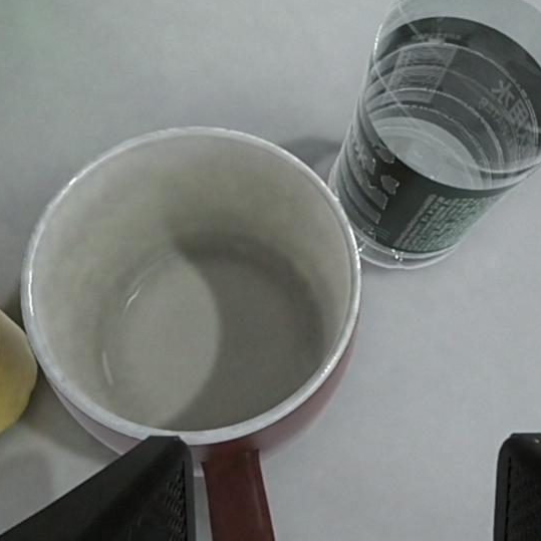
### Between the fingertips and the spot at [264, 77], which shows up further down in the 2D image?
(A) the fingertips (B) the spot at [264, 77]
A

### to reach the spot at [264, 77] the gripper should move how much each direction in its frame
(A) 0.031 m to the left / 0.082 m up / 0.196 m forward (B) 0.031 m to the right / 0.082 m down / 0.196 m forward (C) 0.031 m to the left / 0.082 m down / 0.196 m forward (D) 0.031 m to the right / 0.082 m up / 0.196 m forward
A

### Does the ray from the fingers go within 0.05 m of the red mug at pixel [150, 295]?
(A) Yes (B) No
B

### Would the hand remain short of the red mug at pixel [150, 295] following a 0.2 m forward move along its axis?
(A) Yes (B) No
B

